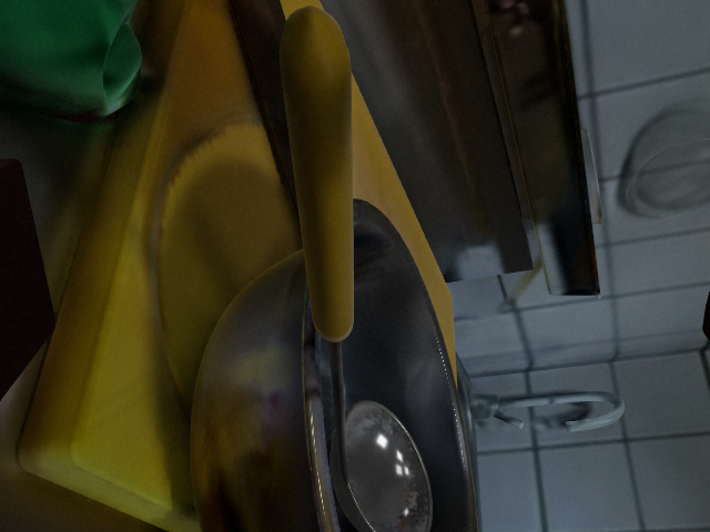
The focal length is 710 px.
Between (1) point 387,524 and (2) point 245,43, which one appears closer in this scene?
(1) point 387,524

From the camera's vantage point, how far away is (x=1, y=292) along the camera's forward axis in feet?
0.235

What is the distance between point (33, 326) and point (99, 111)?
209mm

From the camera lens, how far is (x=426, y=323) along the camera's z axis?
38.2 centimetres

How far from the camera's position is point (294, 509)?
0.706ft

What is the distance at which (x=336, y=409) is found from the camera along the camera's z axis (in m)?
0.240

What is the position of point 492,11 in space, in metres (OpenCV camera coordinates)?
(0.108, -0.200, 0.555)

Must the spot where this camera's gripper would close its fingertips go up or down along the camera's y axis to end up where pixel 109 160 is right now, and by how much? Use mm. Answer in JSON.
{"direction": "up", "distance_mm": 40}

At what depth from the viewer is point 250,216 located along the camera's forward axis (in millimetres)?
353

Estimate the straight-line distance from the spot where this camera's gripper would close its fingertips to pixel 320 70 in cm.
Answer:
3.6

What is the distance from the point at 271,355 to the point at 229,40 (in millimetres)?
197

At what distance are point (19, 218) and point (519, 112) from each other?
1.879 ft

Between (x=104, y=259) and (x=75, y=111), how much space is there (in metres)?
0.057

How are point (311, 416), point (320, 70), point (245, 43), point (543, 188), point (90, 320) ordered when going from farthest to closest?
point (543, 188), point (245, 43), point (90, 320), point (311, 416), point (320, 70)

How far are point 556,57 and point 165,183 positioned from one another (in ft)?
1.236

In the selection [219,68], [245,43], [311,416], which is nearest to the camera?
[311,416]

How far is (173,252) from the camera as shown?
0.916 ft

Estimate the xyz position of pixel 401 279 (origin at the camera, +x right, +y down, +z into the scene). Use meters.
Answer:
(0.024, 0.007, 0.365)

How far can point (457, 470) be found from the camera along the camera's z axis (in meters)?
0.381

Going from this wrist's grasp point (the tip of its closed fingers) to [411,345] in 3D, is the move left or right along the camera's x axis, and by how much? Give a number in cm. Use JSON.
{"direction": "right", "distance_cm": 2.9}

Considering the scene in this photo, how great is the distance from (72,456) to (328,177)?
13.9 cm

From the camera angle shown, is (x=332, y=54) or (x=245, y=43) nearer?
(x=332, y=54)

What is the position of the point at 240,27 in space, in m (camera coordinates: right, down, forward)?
(-0.060, -0.125, 0.371)

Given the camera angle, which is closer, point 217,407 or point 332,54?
point 332,54

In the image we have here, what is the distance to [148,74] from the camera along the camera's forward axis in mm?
303

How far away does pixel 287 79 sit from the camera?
0.107 metres

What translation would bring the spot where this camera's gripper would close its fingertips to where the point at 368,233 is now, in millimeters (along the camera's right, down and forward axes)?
(4, -13, 243)
